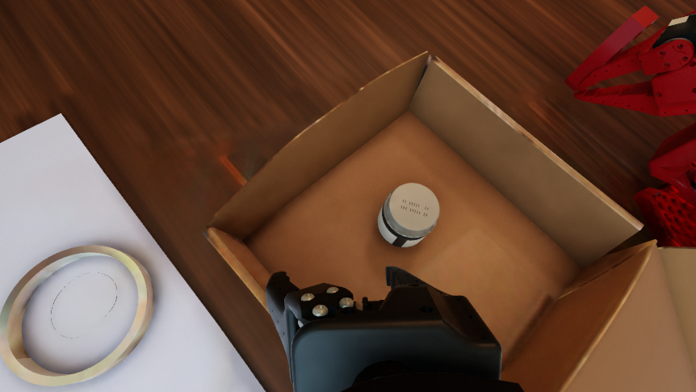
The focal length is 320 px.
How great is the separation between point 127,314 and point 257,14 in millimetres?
312

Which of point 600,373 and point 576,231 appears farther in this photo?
point 576,231

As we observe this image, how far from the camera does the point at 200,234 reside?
0.26 meters

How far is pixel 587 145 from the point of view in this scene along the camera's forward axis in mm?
324

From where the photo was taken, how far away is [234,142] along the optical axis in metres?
0.30

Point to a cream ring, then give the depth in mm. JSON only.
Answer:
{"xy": [14, 319], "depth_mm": 222}

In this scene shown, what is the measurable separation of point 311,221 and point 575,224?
8.34 inches

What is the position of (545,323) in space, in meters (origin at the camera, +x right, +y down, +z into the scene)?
(0.153, 0.099, 0.244)

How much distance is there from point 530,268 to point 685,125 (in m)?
0.26

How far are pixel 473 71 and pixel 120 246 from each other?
0.37 m

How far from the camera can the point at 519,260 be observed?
0.27 metres

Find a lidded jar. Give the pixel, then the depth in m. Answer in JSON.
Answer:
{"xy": [387, 236], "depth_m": 0.253}

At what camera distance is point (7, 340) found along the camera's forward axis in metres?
0.21

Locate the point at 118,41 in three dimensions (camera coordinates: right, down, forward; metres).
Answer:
(-0.225, -0.151, 0.330)

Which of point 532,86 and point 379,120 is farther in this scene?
point 532,86

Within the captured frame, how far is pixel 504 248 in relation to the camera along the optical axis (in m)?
0.27

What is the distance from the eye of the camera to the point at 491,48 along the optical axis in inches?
14.40

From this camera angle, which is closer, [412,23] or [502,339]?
[502,339]

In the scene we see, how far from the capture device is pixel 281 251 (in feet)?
0.85
